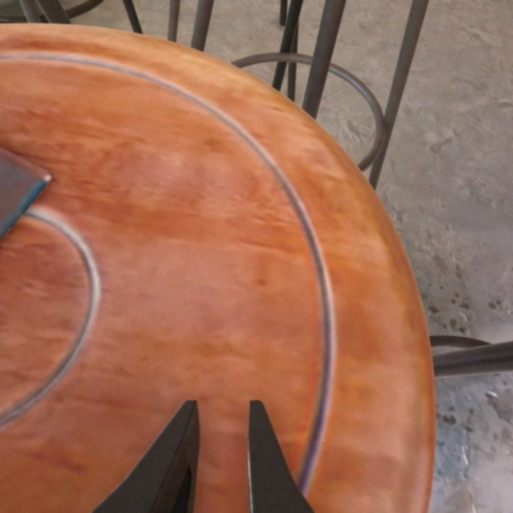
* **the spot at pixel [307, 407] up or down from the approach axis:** Down
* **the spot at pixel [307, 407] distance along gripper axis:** 1.6 cm
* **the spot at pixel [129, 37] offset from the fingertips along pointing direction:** 16.2 cm
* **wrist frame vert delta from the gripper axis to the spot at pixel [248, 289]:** Up 0.9 cm
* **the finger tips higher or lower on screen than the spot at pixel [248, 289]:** Lower
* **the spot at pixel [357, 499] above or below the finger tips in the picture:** Below
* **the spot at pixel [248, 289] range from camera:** 14.8 cm
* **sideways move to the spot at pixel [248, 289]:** Right 0.6 cm
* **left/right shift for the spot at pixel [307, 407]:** Right 2.5 cm
